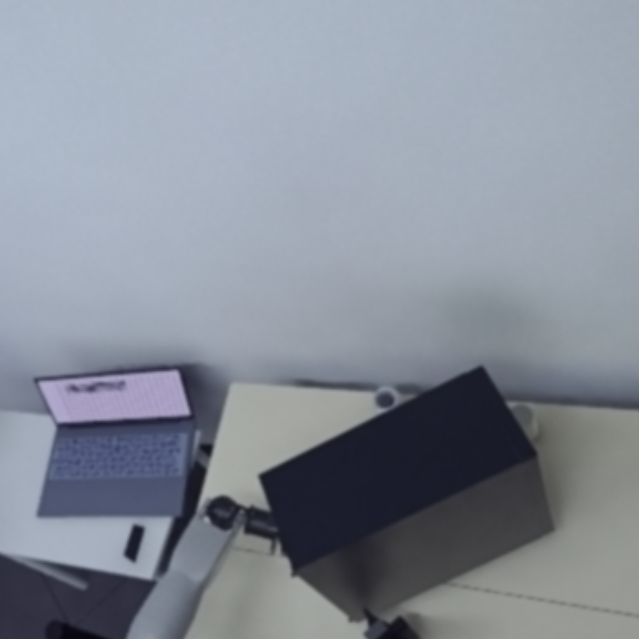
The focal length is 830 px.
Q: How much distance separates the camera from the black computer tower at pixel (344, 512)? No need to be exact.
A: roughly 5 ft
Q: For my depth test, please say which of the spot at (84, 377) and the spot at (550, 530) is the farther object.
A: the spot at (84, 377)
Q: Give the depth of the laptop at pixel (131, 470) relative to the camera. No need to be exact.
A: roughly 7 ft
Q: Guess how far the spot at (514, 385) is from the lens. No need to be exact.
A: roughly 7 ft
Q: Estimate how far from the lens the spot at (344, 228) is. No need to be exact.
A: roughly 5 ft
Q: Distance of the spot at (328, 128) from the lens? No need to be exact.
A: roughly 4 ft
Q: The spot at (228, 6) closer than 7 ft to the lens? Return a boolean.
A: true
